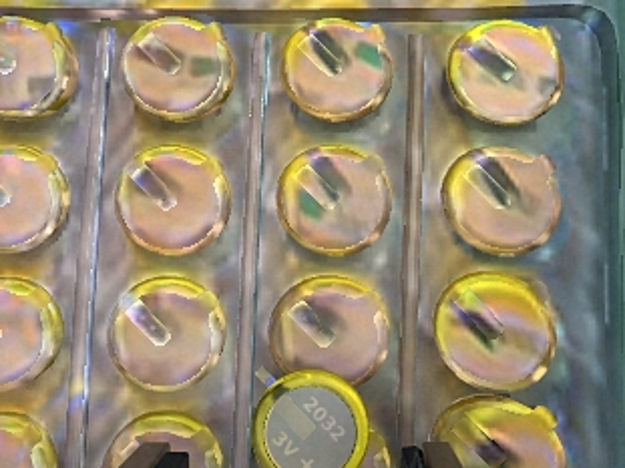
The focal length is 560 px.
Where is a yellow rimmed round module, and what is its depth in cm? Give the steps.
Position in the image: (320, 436)
Opposite edges: (251, 428), (369, 433)
Apparent size = √((369 - 251)² + (433 - 428)²) = 118 px
Physical size ≈ 2.1 cm
Distance from the camera = focal length · physical size / apparent size = 560 · 2.1 / 118 = 10.0 cm
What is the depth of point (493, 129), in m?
0.111
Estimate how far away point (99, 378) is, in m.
0.108
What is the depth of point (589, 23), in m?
0.111
